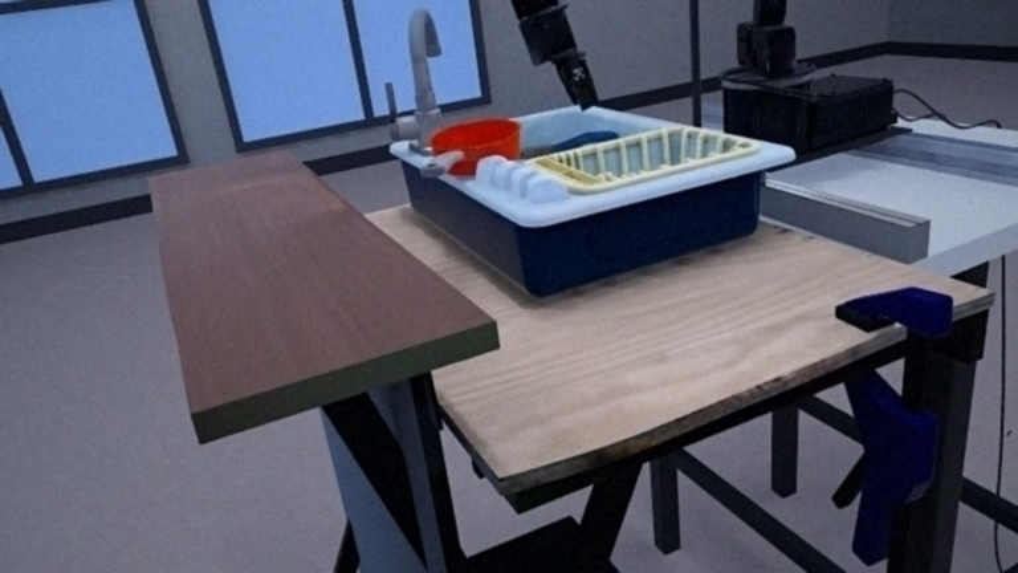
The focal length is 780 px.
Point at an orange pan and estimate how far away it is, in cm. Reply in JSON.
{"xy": [457, 145], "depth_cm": 79.5}
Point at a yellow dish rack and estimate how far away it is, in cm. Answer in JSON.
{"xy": [599, 185], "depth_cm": 62.9}
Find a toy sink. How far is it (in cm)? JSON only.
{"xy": [516, 223], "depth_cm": 62.2}
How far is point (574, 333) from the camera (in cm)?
59.1
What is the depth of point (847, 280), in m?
0.619
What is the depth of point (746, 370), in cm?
51.1
